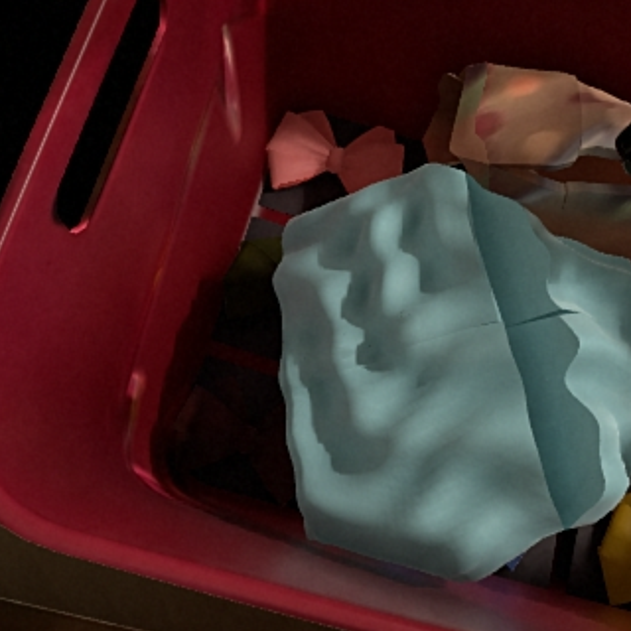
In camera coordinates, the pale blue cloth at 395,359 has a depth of 285 millimetres.
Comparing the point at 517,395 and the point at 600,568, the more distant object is the point at 600,568.
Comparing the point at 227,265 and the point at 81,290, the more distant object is the point at 227,265.
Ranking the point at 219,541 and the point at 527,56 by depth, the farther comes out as the point at 527,56.
